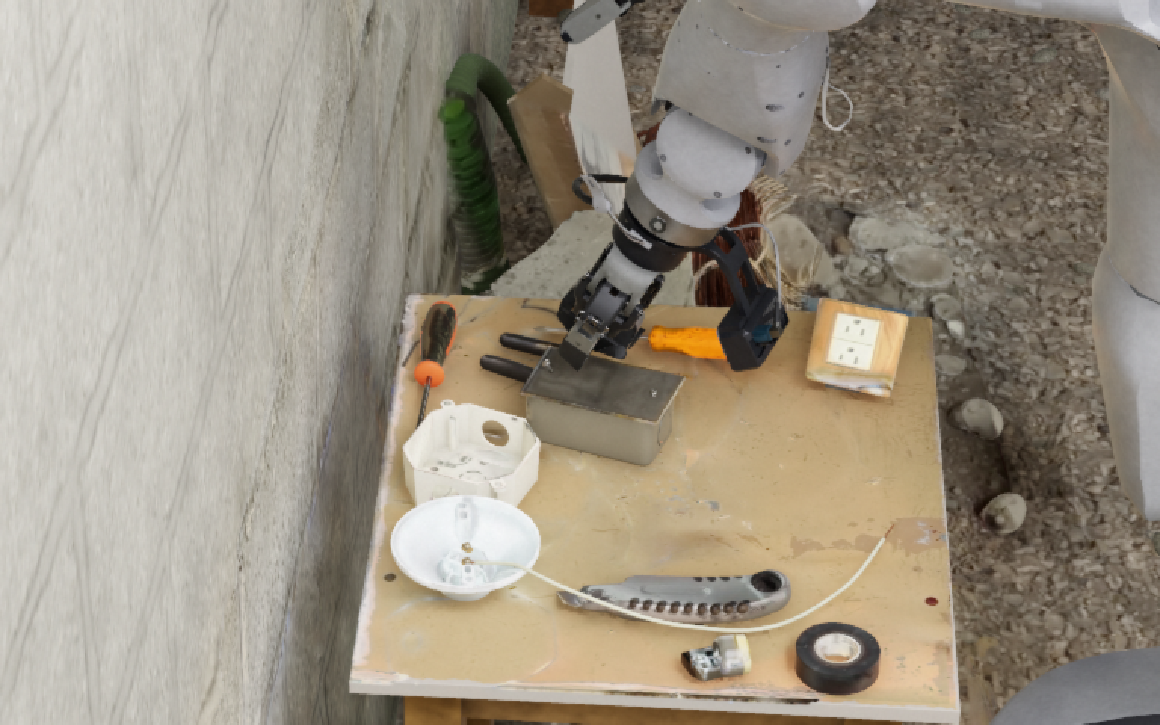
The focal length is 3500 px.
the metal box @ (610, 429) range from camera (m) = 2.6
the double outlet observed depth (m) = 2.7
